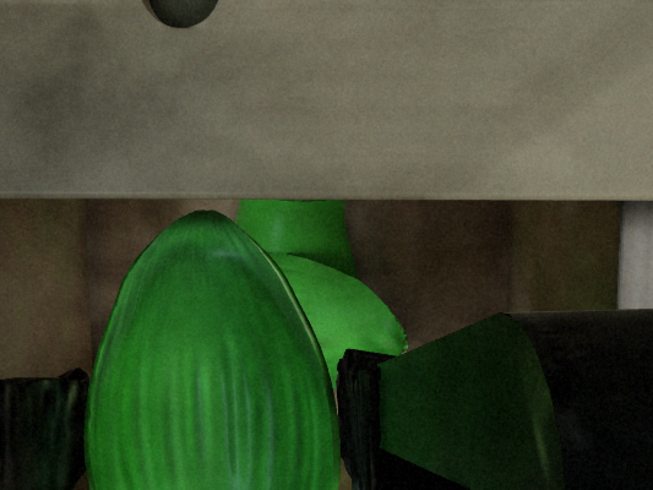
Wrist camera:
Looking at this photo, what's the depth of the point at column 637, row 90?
8.1 centimetres
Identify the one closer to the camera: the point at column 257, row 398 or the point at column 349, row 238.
The point at column 257, row 398
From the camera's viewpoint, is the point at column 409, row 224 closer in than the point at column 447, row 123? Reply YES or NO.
NO
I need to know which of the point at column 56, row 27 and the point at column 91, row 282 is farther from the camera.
The point at column 91, row 282
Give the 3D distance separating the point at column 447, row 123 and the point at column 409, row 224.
9.8 centimetres
